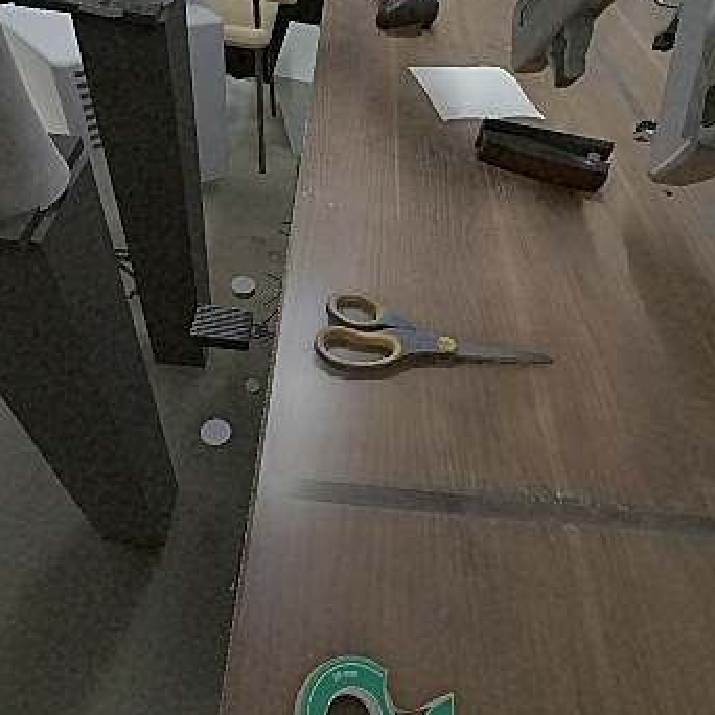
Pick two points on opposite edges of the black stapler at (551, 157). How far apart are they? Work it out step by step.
Real size ≈ 15.4 cm
Opposite edges: (474, 142), (610, 169)
Apparent size = √((610 - 474)² + (169 - 142)²) = 139 px
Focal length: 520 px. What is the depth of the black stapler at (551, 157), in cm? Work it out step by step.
Depth = focal length × real size / apparent size = 520 × 15.4 / 139 = 57.6 cm
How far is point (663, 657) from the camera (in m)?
0.311
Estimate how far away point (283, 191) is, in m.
1.988
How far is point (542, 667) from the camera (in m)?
0.301
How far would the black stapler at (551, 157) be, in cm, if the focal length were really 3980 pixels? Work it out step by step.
Depth = focal length × real size / apparent size = 3980 × 15.4 / 139 = 440.9 cm
